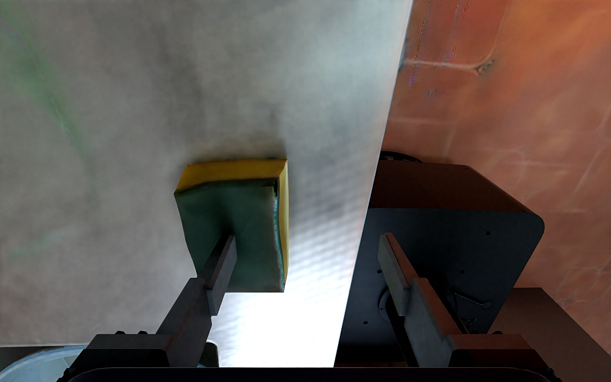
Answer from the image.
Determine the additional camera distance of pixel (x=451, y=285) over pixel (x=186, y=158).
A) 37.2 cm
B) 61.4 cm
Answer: B
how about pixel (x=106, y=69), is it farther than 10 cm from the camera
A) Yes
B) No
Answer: A
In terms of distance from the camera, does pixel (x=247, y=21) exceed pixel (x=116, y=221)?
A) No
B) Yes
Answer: A
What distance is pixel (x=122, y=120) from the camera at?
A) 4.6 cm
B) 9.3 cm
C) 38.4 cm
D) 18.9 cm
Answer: D
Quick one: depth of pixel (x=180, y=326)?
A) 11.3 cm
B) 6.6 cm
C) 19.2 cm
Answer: A
